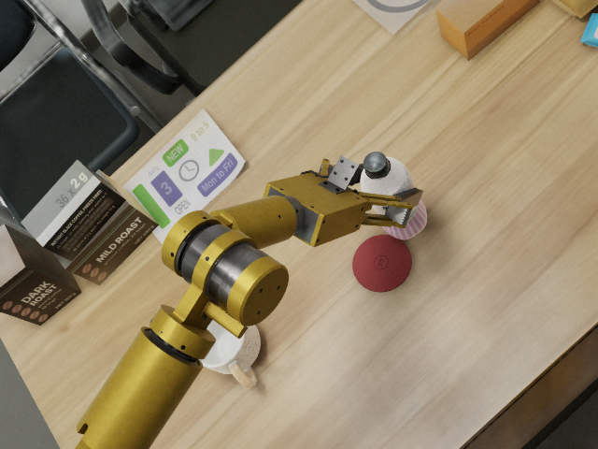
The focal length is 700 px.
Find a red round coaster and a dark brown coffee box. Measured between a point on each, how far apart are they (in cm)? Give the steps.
Red round coaster: at (377, 260), depth ≈ 107.6 cm
Dark brown coffee box: at (122, 222), depth ≈ 116.0 cm
Difference in the image plane ≈ 41.4 cm
Depth difference = 116.0 - 107.6 = 8.4 cm
Total distance = sqrt(difference in the image plane^2 + depth difference^2) = sqrt(41.4^2 + 8.4^2) = 42.2 cm
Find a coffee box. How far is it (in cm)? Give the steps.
Location: (49, 222)
Edge pixels: (42, 246), (102, 178)
Size in the image = sqrt((102 - 42)^2 + (246 - 178)^2) = 91 px
Real size ≈ 13.9 cm
Depth = focal length * real size / size in the image = 700 * 13.9 / 91 = 106.9 cm
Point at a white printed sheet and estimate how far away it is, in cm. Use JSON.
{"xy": [177, 188], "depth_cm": 124.3}
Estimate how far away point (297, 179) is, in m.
0.815
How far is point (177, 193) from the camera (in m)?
1.239
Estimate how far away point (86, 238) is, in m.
1.134
